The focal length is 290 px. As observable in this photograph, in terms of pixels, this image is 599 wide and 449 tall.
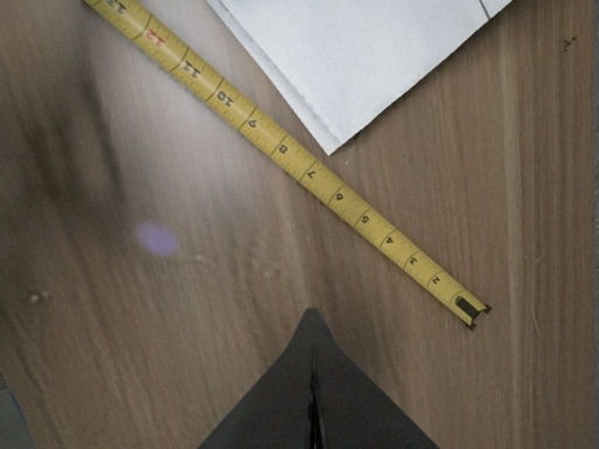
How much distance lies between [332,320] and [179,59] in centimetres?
20.8

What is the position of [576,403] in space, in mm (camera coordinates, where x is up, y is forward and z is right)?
(-170, 272, 262)

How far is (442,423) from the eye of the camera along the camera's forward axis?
0.841 ft

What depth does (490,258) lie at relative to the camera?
0.231 metres

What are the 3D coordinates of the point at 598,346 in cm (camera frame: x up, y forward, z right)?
(-11.2, 26.2, 27.3)

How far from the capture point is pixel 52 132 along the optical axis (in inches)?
6.94

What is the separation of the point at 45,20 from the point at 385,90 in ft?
0.674

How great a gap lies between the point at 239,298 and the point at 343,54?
0.180 m

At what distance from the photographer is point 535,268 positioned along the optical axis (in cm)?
23.8

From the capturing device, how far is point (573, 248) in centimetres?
23.9

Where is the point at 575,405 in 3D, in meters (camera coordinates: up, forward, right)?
(-0.171, 0.272, 0.261)

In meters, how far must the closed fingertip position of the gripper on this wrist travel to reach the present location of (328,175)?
0.110

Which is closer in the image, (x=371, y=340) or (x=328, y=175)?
(x=328, y=175)

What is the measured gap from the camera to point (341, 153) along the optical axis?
20.0 cm

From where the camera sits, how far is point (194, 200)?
0.194 m

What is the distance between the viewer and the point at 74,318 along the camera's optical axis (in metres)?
0.199

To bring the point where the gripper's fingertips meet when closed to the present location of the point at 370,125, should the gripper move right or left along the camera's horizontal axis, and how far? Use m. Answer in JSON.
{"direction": "right", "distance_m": 0.044}

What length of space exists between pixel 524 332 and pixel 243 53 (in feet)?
1.030

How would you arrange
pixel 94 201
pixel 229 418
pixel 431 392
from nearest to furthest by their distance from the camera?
pixel 229 418
pixel 94 201
pixel 431 392

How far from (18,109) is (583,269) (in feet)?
1.410

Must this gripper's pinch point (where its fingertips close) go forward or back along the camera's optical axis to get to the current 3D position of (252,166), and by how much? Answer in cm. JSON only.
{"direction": "forward", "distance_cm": 8.1}

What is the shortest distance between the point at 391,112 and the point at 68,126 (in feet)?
0.683

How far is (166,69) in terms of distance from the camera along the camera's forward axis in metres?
0.171

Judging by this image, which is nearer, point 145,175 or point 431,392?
point 145,175

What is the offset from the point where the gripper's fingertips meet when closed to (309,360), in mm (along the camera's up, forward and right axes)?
(4, -43, -3)

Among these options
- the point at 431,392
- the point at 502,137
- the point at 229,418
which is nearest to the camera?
the point at 229,418
